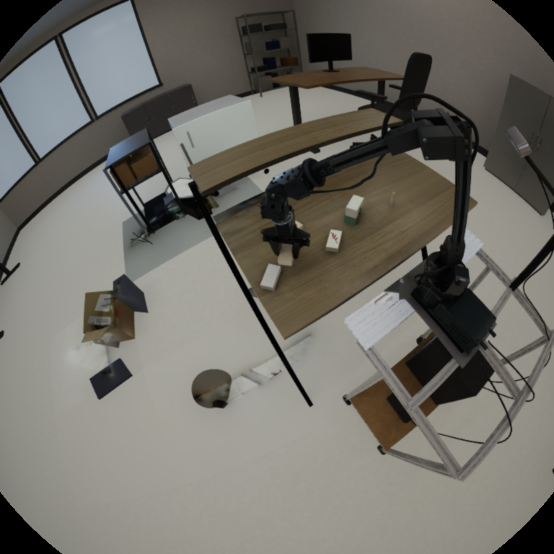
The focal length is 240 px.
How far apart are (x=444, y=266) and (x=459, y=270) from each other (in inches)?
1.81

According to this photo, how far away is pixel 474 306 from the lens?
374 millimetres

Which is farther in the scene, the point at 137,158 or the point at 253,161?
the point at 137,158

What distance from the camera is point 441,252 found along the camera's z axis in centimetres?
40.7

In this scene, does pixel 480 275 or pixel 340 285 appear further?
pixel 480 275

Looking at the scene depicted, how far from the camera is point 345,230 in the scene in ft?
1.993

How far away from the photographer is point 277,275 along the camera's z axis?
1.782ft

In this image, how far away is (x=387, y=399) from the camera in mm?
801

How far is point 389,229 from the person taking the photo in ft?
1.939

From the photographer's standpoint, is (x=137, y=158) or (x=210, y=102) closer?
(x=137, y=158)

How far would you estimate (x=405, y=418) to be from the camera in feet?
2.401

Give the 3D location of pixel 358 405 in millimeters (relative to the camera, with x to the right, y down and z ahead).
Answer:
(322, 508, 830)

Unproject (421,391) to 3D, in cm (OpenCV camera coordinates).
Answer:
(27.8, 22.0, 37.1)

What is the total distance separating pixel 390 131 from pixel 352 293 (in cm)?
34.4

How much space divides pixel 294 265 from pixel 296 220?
155mm

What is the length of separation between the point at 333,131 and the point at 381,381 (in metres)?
0.955

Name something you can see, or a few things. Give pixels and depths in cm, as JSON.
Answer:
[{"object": "white block", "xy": [268, 280], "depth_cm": 53.7}]

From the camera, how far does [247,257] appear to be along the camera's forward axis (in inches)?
23.69
